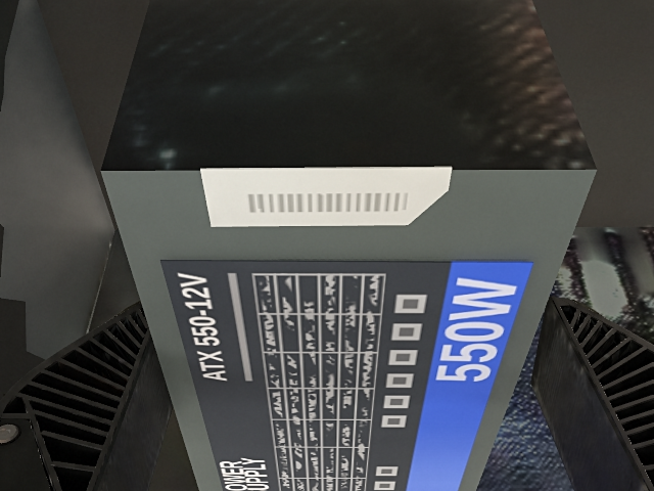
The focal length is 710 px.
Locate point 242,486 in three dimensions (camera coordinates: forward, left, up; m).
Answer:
(0.195, 0.023, -0.066)

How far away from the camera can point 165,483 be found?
0.829ft

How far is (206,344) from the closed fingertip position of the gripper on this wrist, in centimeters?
5.0

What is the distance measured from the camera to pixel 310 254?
0.125 metres

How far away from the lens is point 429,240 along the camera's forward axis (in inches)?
4.81

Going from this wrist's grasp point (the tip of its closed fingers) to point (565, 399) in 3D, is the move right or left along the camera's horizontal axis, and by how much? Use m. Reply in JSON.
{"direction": "right", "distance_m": 0.050}

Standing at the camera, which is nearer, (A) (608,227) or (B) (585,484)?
(B) (585,484)

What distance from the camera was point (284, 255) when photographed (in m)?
0.125

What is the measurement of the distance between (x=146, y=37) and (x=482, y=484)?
19.3 centimetres

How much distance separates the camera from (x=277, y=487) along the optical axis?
0.196 m

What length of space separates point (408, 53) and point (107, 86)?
0.585 ft

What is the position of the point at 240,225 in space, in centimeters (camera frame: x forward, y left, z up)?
(11.9, 1.4, 0.3)

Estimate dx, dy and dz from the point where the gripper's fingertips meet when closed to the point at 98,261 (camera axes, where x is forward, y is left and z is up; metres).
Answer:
(0.127, 0.103, 0.009)

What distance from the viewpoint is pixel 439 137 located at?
115mm

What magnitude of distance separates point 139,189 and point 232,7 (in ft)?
0.161

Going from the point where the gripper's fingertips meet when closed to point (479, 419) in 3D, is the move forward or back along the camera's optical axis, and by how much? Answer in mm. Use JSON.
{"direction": "back", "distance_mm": 19}

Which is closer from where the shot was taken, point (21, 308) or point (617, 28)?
point (21, 308)

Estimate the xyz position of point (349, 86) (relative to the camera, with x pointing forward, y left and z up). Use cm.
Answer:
(12.4, -0.4, 2.8)

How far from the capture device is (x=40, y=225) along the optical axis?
25.1 cm

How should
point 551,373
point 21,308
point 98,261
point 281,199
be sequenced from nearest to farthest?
1. point 281,199
2. point 551,373
3. point 21,308
4. point 98,261

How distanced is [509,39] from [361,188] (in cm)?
4.6

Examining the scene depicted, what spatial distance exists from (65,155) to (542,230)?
21.0 cm

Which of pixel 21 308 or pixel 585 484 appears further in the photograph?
pixel 21 308

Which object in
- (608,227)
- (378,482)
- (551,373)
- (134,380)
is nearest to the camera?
(134,380)

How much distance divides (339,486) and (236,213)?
0.355 ft

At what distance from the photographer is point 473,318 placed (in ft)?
0.449

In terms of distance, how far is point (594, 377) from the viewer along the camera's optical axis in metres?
0.139
